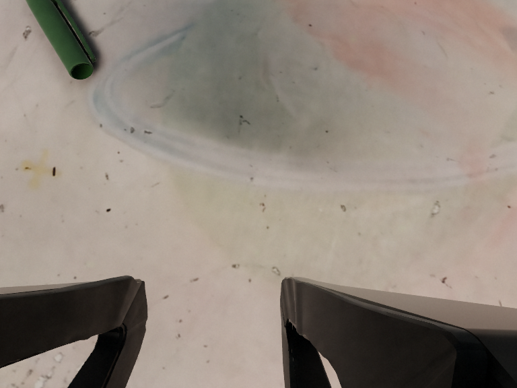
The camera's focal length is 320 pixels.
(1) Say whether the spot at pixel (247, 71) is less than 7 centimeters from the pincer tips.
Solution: Nope.
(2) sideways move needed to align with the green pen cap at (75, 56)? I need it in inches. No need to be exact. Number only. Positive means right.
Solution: -3
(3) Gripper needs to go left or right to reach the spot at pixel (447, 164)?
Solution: right
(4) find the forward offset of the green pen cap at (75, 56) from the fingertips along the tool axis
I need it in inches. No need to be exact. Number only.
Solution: 4
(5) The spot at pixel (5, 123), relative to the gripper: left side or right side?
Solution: left
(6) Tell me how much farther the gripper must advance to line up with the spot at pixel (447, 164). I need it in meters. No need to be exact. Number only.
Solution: 0.08
